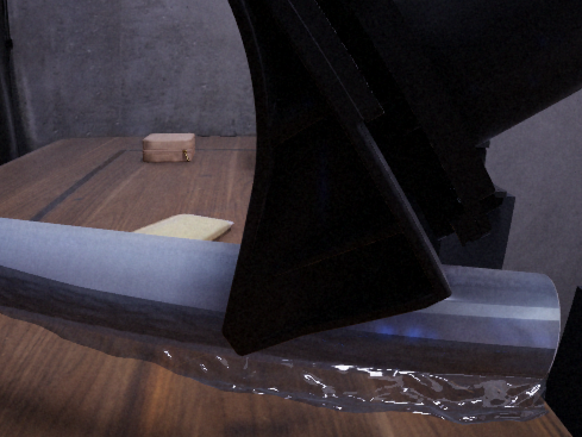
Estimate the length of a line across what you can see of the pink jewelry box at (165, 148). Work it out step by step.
Real size ≈ 10.6 cm
Opposite edges: (142, 148), (194, 148)
Apparent size = 194 - 142 = 52 px
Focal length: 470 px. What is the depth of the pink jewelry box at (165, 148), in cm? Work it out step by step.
Depth = focal length × real size / apparent size = 470 × 10.6 / 52 = 95.8 cm
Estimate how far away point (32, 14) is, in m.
1.100
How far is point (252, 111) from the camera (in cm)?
125.2
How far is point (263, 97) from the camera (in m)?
0.113
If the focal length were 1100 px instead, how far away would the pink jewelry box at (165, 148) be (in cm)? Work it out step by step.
Depth = focal length × real size / apparent size = 1100 × 10.6 / 52 = 224.2 cm
